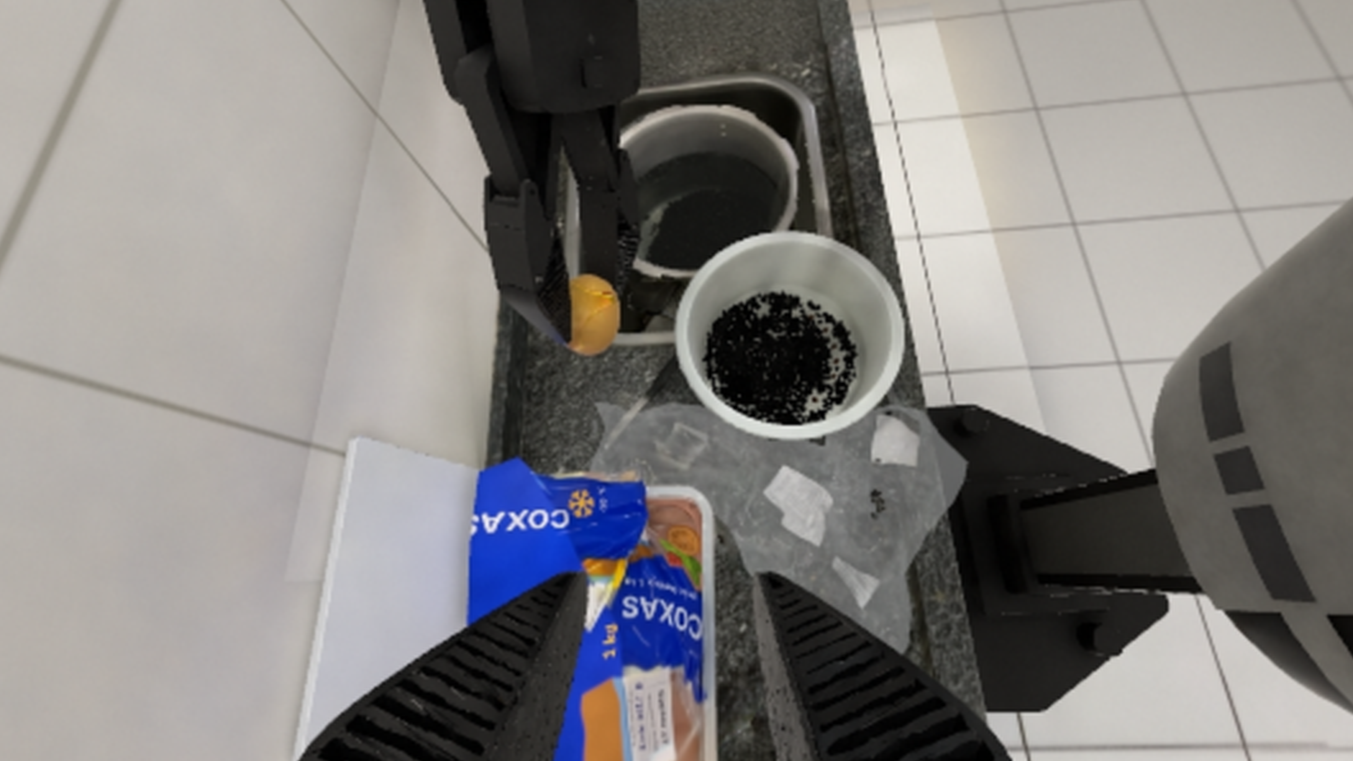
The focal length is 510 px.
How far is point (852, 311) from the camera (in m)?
0.648
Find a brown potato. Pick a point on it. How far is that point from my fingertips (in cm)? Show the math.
Where the fingertips would meet: at (670, 581), depth ≈ 11.7 cm
Brown potato: at (595, 303), depth ≈ 29.3 cm
Ahead = object depth − fingertip depth = 29.3 − 11.7 = 17.6 cm
Right of the fingertips ≈ -5.0 cm
Down from the fingertips ≈ -9.5 cm
Straight-line distance = √(ahead² + right² + down²) = √(17.6² + (-5.0)² + (-9.5)²) = 20.6 cm
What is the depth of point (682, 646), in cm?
45.7
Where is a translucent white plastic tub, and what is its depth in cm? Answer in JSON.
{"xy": [711, 759], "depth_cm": 44.4}
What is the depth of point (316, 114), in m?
0.386
